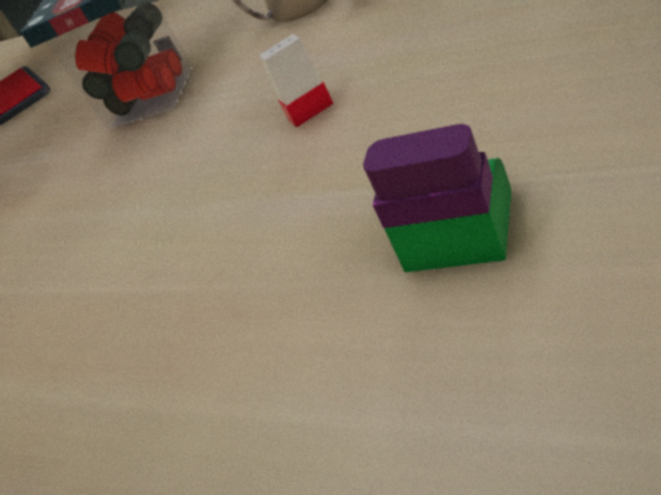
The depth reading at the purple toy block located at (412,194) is 428 millimeters.
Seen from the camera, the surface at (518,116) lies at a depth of 543 millimeters.
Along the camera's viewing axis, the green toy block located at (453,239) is 444 millimeters out.
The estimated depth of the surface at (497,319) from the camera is 419 millimeters.
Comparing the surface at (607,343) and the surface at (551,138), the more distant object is the surface at (551,138).
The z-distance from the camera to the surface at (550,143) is 508 millimeters.
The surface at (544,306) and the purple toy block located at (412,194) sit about 92 millimeters from each other.
